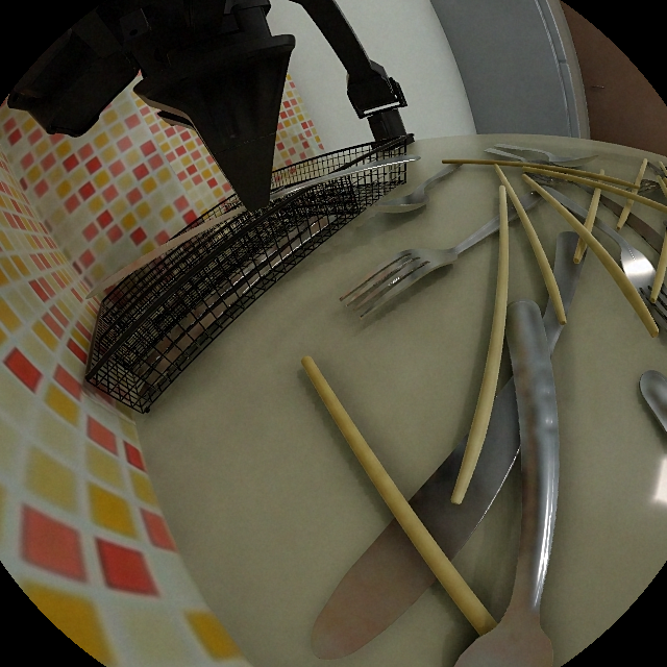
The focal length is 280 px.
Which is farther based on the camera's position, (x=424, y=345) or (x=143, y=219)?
(x=143, y=219)

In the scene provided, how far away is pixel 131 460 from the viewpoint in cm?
10.3

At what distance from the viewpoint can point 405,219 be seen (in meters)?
0.187

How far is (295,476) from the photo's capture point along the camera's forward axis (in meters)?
0.085

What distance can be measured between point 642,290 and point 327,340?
0.154m

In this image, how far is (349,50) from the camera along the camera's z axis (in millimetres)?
251

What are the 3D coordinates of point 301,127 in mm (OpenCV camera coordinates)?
(-82, -531, 579)

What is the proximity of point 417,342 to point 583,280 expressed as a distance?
3.40 inches

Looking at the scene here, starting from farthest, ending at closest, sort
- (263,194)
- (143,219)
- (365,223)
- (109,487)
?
(143,219)
(365,223)
(263,194)
(109,487)

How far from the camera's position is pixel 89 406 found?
0.101 metres

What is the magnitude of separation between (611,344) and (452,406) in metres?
0.068

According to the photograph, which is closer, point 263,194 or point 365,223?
point 263,194

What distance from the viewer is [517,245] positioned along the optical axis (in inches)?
4.79

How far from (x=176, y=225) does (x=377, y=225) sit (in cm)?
29.1

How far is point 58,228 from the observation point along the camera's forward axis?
8.24 inches

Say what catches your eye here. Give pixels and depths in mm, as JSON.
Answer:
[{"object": "knife", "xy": [114, 278], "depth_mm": 111}, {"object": "bamboo chopstick", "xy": [628, 294], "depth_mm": 49}, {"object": "yellow chopstick", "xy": [471, 607], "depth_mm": 35}]

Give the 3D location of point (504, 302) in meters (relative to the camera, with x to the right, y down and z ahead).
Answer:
(0.066, -0.012, 0.092)

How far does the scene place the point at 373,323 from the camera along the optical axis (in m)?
0.123
